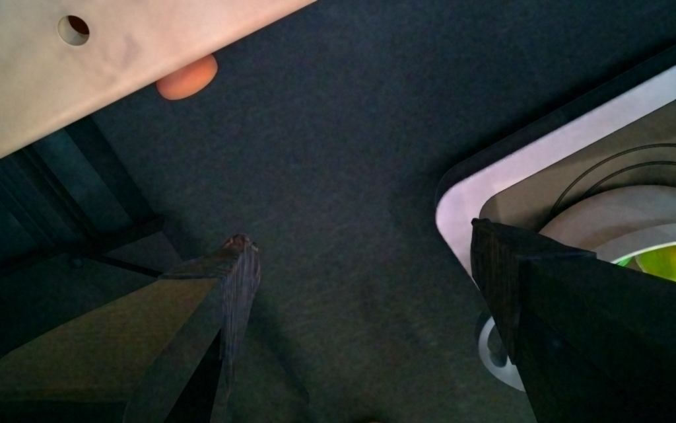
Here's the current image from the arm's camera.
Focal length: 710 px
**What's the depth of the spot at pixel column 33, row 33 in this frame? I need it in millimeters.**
195 mm

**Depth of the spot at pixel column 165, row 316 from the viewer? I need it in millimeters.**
103 mm

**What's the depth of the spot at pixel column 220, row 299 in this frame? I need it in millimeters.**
124 mm

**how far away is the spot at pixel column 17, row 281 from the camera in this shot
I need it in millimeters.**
343 mm

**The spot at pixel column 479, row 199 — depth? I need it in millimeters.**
318 mm

